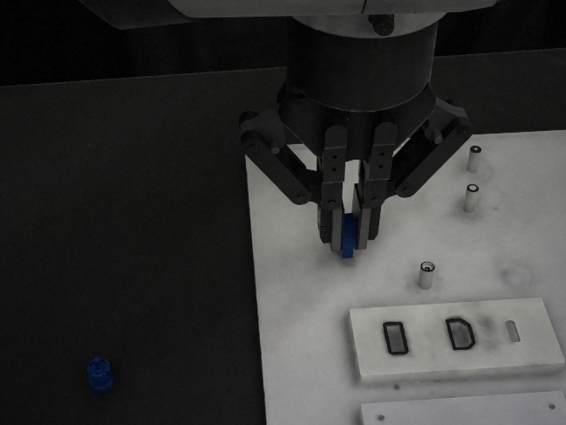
* **depth order the spot at (428, 249) vs the spot at (450, 366) - farther:** The spot at (428, 249).
* **depth order the spot at (0, 175) vs the small blue cylinder seen at (101, 373) - farther:** The spot at (0, 175).
* **depth order the spot at (446, 324) vs the spot at (305, 2) - farther:** The spot at (446, 324).
* **depth order the spot at (439, 218) vs the spot at (492, 373) - farther:** The spot at (439, 218).
* **estimated 3D distance, the spot at (428, 249) to the small blue cylinder seen at (101, 373):** 22 centimetres.
* **distance between the spot at (305, 2) and the spot at (450, 366):** 26 centimetres.
* **the spot at (446, 324)–the spot at (0, 175) distance:** 32 centimetres.
